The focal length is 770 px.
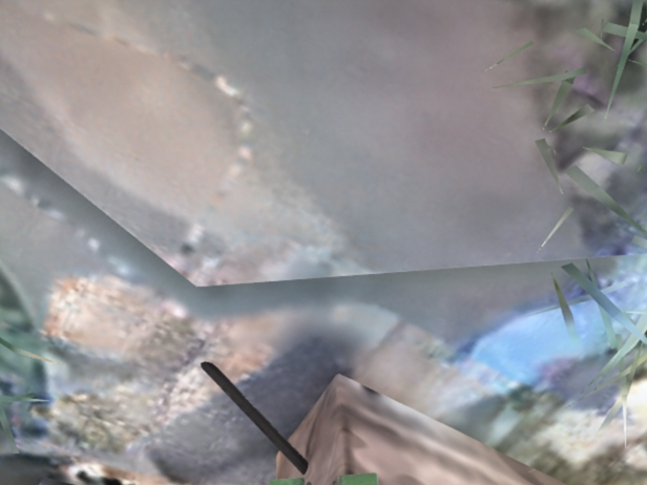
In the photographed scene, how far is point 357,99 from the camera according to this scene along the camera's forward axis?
174mm

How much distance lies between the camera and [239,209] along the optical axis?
0.628 feet

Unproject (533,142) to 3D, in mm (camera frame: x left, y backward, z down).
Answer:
(-48, -177, -23)

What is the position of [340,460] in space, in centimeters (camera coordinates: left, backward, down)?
(-0.4, -19.0, 5.4)

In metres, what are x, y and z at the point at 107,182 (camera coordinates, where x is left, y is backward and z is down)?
(0.053, -0.189, -0.015)

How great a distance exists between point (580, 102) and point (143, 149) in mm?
102

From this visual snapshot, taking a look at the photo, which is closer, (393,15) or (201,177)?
(393,15)

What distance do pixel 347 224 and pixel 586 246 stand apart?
0.196 ft

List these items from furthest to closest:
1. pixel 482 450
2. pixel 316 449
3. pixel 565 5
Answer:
pixel 482 450, pixel 316 449, pixel 565 5

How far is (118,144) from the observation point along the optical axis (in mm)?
184

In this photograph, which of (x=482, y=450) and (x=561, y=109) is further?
(x=482, y=450)

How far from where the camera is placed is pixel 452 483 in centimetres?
20.7

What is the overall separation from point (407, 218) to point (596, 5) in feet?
0.210

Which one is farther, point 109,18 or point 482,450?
point 482,450

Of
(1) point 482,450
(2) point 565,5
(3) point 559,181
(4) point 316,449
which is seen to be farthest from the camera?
(1) point 482,450

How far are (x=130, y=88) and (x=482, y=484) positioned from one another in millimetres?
142

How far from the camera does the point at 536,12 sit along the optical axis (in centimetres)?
16.1

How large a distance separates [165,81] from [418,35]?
0.058 m

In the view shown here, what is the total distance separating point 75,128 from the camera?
18.2cm

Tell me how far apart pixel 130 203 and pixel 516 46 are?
0.325 ft

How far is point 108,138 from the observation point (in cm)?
18.3

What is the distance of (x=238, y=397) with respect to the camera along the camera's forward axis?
21.8 cm

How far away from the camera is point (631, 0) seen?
0.159m
